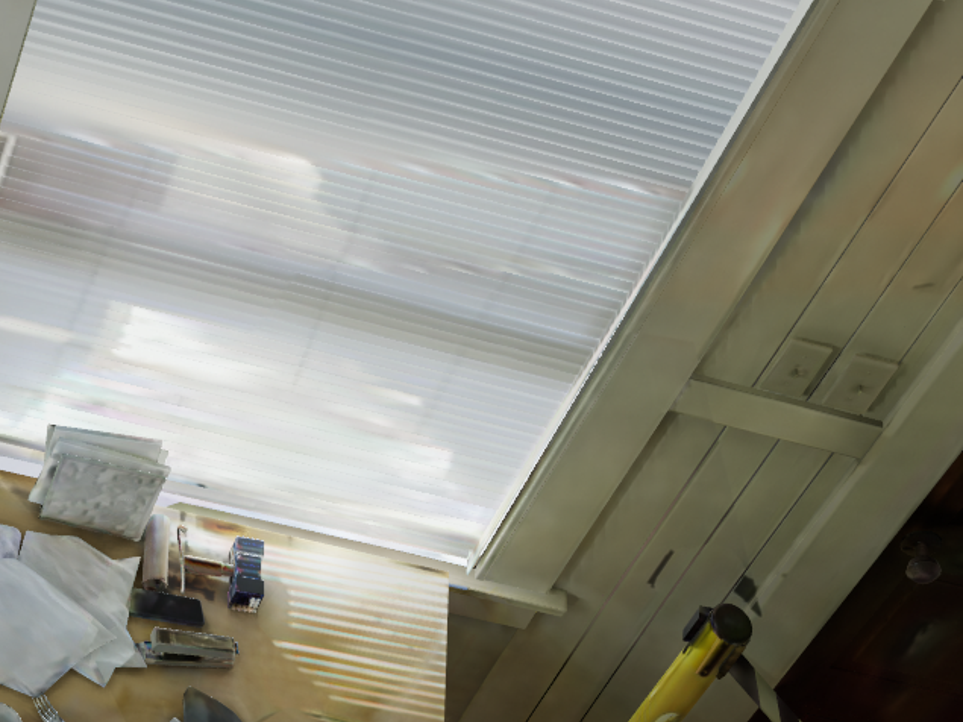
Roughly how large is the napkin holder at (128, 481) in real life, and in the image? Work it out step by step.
Physical size ≈ 17.4 cm
Edges: (42, 466), (159, 492)
Size in pixels = √((159 - 42)² + (492 - 466)²) = 120 px
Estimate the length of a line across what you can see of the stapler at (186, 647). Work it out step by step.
Physical size ≈ 14.9 cm
Edges: (135, 644), (237, 651)
Size in pixels = √((237 - 135)² + (651 - 644)²) = 102 px
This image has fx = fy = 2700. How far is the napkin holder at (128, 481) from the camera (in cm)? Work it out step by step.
Depth = focal length × physical size / size in pixels = 2700 × 17.4 / 120 = 391.5 cm
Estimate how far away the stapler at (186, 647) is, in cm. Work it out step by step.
Depth = focal length × physical size / size in pixels = 2700 × 14.9 / 102 = 394.4 cm
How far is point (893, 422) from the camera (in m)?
3.896
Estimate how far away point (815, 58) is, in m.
3.361
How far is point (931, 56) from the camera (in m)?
3.376
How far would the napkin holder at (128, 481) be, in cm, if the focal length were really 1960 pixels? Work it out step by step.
Depth = focal length × physical size / size in pixels = 1960 × 17.4 / 120 = 284.2 cm
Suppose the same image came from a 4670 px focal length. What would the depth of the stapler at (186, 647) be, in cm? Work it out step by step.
Depth = focal length × physical size / size in pixels = 4670 × 14.9 / 102 = 682.2 cm
